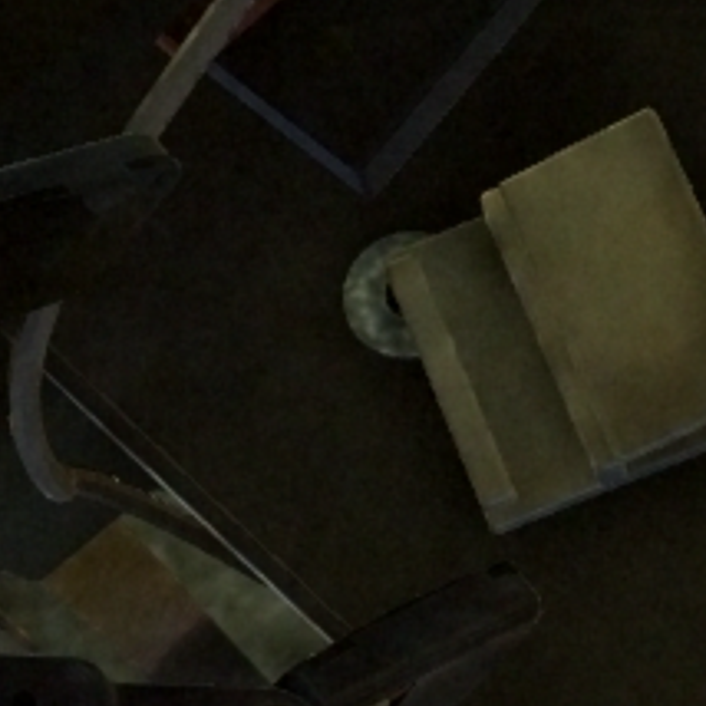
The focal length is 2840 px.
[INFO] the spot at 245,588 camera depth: 1.198 metres.
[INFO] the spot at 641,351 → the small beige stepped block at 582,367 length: 0.008 metres.
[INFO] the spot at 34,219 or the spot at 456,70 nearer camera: The spot at 34,219.
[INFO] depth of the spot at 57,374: 0.415 metres.
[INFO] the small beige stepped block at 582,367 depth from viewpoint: 0.385 metres.
